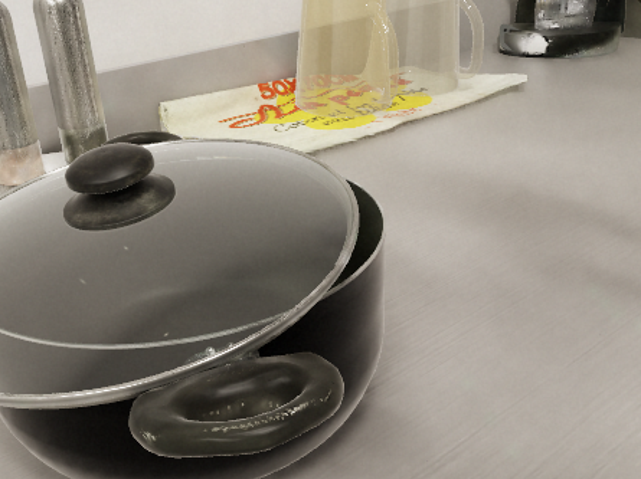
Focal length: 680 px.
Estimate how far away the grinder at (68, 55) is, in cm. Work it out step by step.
Actual size ≈ 5.0 cm
Opposite edges: (43, 61), (92, 51)
Size in the image = √((92 - 43)² + (61 - 51)²) = 50 px
Distance = focal length × actual size / size in the image = 680 × 5.0 / 50 = 68.0 cm
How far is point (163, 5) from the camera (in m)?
0.914
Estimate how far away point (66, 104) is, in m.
0.710
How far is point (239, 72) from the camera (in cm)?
99.7
